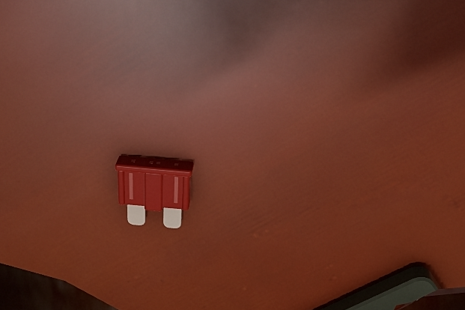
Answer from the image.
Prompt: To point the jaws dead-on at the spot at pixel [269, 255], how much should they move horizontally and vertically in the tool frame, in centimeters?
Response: right: 0.7 centimeters; down: 5.2 centimeters

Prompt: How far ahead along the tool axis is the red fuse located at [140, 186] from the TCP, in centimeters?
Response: 7.8 centimeters

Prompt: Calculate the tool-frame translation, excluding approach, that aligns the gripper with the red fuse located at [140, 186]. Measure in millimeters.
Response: left: 27 millimeters; down: 27 millimeters

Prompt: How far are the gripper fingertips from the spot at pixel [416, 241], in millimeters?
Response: 103 millimeters

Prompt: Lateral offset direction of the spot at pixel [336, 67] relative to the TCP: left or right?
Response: right

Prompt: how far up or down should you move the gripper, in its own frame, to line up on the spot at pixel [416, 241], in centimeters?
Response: down: 4.5 centimeters

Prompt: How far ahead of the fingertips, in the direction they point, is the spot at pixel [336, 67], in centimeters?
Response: 7.8 centimeters

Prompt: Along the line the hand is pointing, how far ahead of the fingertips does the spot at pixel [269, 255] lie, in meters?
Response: 0.082 meters

